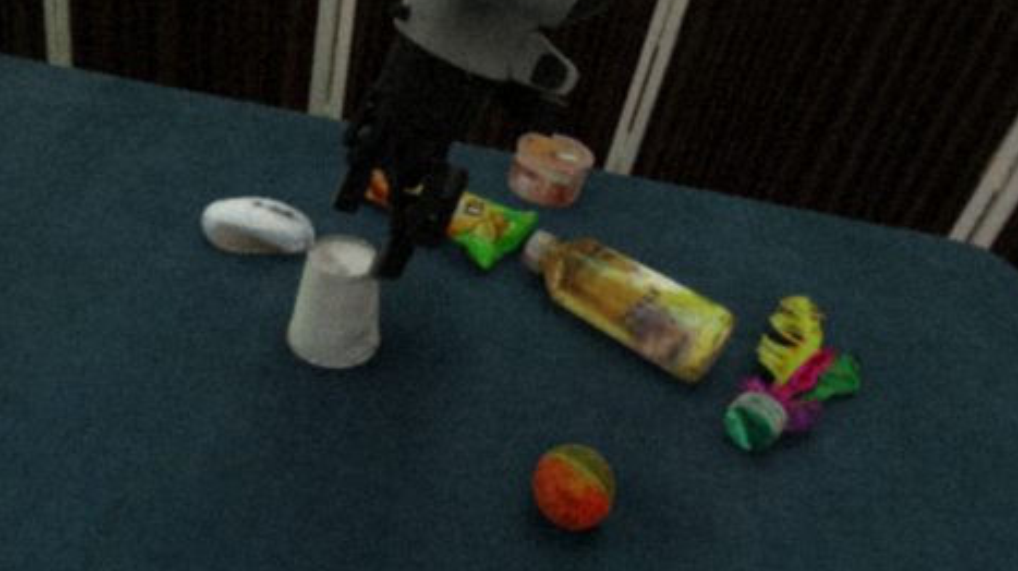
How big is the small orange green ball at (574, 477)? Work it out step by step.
Actual size ≈ 5.2 cm
Edges: (574, 444), (574, 529)
Size in pixels = 529 − 444 = 85 px
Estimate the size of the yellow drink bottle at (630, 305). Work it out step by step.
Actual size ≈ 17.5 cm
Edges: (540, 258), (721, 353)
Size in pixels = √((721 − 540)² + (353 − 258)²) = 204 px
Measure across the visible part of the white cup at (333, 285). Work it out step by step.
Actual size ≈ 10.3 cm
Edges: (333, 235), (333, 368)
Size in pixels = 368 − 235 = 133 px
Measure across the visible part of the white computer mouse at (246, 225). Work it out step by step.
Actual size ≈ 9.7 cm
Edges: (202, 225), (311, 225)
Size in pixels = 311 − 202 = 109 px
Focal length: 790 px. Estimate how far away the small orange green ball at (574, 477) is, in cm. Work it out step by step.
Depth = focal length × actual size / size in pixels = 790 × 5.2 / 85 = 48.3 cm
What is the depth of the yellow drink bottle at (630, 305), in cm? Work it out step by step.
Depth = focal length × actual size / size in pixels = 790 × 17.5 / 204 = 67.8 cm
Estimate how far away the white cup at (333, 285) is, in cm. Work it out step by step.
Depth = focal length × actual size / size in pixels = 790 × 10.3 / 133 = 61.2 cm
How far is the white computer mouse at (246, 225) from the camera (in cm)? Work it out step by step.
Depth = focal length × actual size / size in pixels = 790 × 9.7 / 109 = 70.3 cm
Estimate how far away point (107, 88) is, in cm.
94.2
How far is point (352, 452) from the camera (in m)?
0.545
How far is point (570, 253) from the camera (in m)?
0.699
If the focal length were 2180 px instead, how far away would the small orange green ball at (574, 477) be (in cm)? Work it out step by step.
Depth = focal length × actual size / size in pixels = 2180 × 5.2 / 85 = 133.4 cm
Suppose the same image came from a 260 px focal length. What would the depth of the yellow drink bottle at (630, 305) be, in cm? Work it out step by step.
Depth = focal length × actual size / size in pixels = 260 × 17.5 / 204 = 22.3 cm
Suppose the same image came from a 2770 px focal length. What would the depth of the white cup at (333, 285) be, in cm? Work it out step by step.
Depth = focal length × actual size / size in pixels = 2770 × 10.3 / 133 = 214.5 cm
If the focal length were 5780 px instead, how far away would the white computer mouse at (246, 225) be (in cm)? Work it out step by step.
Depth = focal length × actual size / size in pixels = 5780 × 9.7 / 109 = 514.4 cm
